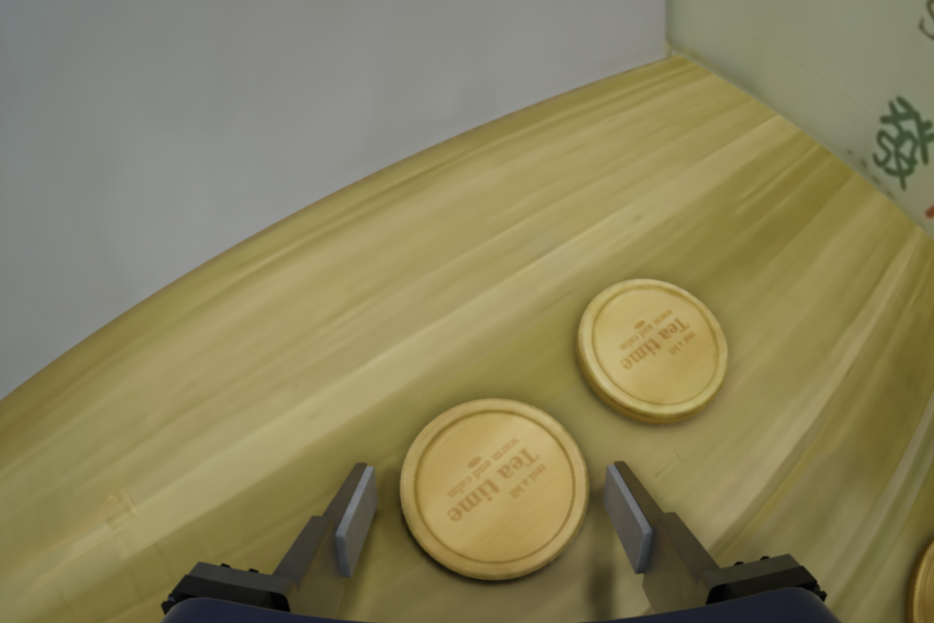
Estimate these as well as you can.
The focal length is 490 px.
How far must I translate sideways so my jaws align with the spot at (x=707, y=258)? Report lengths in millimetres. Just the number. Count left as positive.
-127
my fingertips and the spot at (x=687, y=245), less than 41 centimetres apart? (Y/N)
Y
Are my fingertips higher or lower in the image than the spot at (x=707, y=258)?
lower
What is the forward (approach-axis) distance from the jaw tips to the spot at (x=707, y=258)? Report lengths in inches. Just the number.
3.7
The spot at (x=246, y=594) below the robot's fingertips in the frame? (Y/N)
Y
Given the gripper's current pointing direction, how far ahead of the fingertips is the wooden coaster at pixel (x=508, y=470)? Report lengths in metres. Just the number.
0.009
